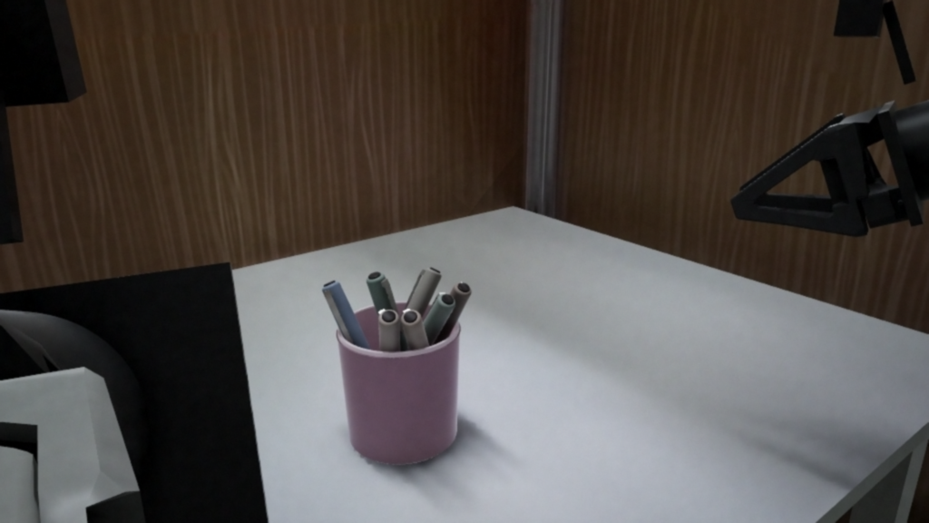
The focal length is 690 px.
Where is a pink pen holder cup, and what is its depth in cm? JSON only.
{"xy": [384, 401], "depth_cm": 48.7}
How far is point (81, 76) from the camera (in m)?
0.174
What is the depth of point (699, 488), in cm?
48.1
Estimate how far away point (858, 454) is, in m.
0.516
